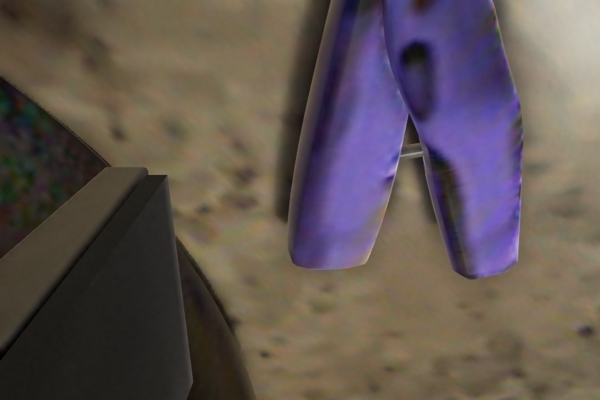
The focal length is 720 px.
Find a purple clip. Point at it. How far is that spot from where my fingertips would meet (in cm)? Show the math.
Where the fingertips would meet: at (419, 279), depth ~ 7.5 cm
Purple clip: at (345, 149), depth ~ 10.4 cm
Ahead = object depth - fingertip depth = 10.4 - 7.5 = 2.9 cm
Right of the fingertips ~ -0.9 cm
Down from the fingertips ~ -1.7 cm
Straight-line distance = sqrt(ahead**2 + right**2 + down**2) = sqrt(2.9**2 + (-0.9)**2 + (-1.7)**2) = 3.5 cm
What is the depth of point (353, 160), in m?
0.11
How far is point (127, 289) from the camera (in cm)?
5.7
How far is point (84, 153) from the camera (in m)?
0.12
